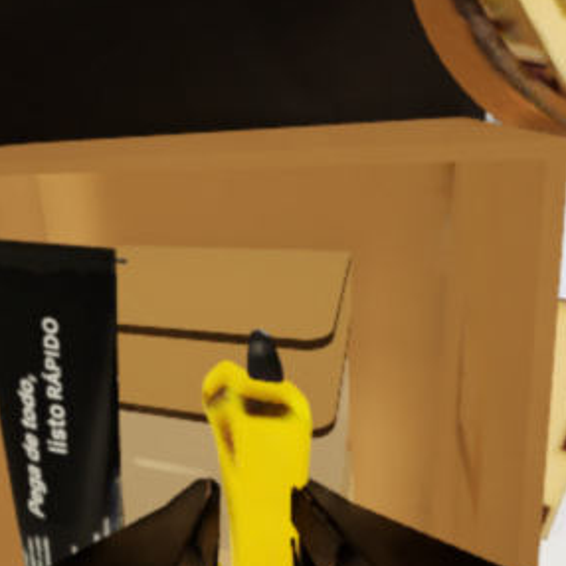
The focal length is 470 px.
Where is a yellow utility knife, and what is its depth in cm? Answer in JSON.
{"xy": [246, 428], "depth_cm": 10.6}
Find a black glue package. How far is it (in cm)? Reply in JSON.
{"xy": [38, 289], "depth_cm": 12.1}
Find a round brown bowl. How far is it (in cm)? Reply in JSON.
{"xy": [499, 78], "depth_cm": 11.2}
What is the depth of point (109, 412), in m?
0.123
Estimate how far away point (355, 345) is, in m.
0.186
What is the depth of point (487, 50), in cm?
10.8
